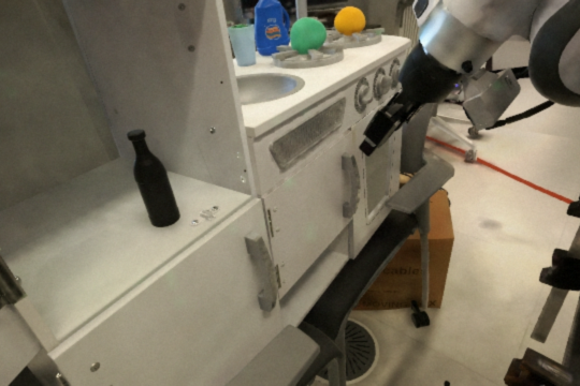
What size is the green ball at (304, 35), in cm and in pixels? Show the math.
Physical size ≈ 6.3 cm
Edge pixels: (290, 35), (326, 35)
Apparent size = 326 - 290 = 36 px
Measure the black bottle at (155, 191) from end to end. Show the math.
Physical size ≈ 9.8 cm
Edge pixels: (139, 140), (167, 226)
Apparent size = sqrt((167 - 139)^2 + (226 - 140)^2) = 90 px
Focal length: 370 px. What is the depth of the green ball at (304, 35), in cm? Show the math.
Distance from the camera = focal length * physical size / apparent size = 370 * 6.3 / 36 = 64.8 cm
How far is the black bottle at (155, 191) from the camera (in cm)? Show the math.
Distance from the camera = focal length * physical size / apparent size = 370 * 9.8 / 90 = 40.3 cm
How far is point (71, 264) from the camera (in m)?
0.365
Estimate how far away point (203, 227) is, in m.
0.399
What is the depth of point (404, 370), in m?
1.068
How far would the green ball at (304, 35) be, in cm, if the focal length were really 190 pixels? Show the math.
Distance from the camera = focal length * physical size / apparent size = 190 * 6.3 / 36 = 33.2 cm
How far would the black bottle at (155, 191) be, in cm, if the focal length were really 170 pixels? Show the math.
Distance from the camera = focal length * physical size / apparent size = 170 * 9.8 / 90 = 18.5 cm
